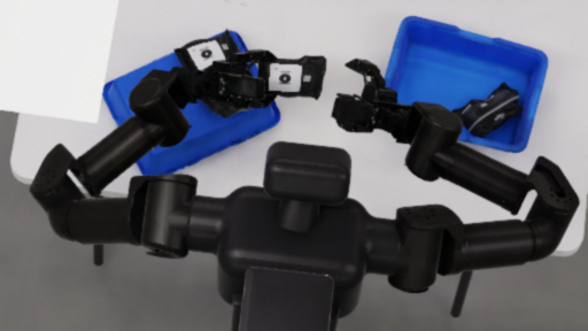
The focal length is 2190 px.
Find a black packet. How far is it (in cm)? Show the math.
Pixel: (298, 70)
Endpoints: (291, 58), (291, 97)
Span in pixels = 97 − 58 = 39 px
Actual span ≈ 7.9 cm
Distance = focal length × actual span / span in pixels = 2190 × 7.9 / 39 = 443.6 cm
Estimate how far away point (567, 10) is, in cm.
470.7
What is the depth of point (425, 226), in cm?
382.8
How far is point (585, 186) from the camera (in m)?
4.57
